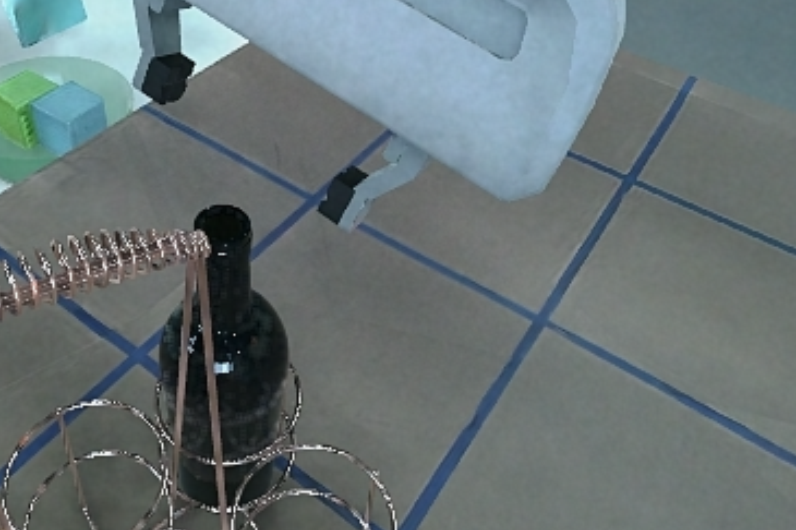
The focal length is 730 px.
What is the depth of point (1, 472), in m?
0.507
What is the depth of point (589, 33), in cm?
20.1
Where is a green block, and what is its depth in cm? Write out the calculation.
Location: (9, 101)
Edges: (6, 137), (29, 70)
Span in pixels = sqrt((29 - 6)^2 + (137 - 70)^2) = 71 px
True span ≈ 8.6 cm
Depth = focal length * true span / span in pixels = 730 * 8.6 / 71 = 88.4 cm
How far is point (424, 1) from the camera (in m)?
0.227
